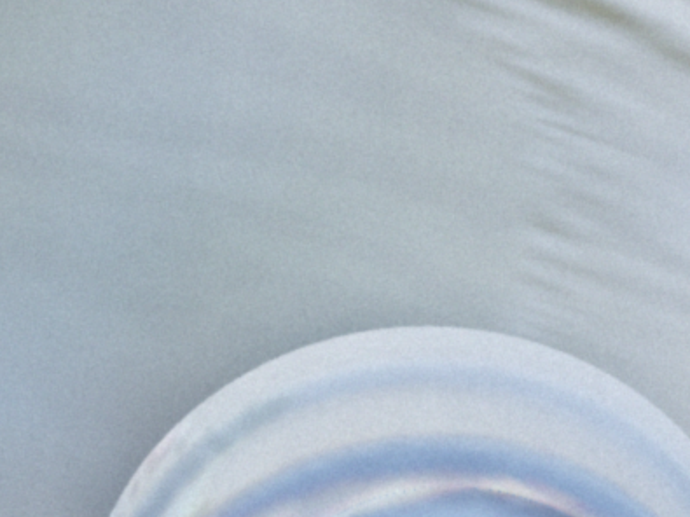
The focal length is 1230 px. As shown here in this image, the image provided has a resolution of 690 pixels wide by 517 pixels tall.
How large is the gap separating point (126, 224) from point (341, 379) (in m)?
0.056

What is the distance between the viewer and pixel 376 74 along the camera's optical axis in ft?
0.558

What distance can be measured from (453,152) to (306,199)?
0.022 meters

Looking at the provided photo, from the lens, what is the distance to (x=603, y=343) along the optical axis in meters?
0.176

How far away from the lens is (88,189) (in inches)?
6.86

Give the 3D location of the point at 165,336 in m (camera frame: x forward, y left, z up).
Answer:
(0.178, 0.026, -0.011)

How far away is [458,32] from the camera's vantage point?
0.553 ft

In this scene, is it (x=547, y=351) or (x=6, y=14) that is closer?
(x=547, y=351)

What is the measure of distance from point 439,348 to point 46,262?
0.069 meters

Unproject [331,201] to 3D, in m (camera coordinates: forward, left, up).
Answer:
(0.174, 0.002, 0.008)

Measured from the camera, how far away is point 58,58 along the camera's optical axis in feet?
0.561

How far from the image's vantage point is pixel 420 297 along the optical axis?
176 mm

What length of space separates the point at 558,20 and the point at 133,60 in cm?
5.8

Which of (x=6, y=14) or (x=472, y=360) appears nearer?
(x=472, y=360)

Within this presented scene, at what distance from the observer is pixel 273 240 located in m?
0.175

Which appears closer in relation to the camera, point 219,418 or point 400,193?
point 219,418

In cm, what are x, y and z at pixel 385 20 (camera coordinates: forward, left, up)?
(16.9, -0.6, 3.3)

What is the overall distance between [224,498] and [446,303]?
6.0 centimetres

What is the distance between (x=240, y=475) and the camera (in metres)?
0.127

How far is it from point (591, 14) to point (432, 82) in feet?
0.077

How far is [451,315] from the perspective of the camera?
6.93 inches
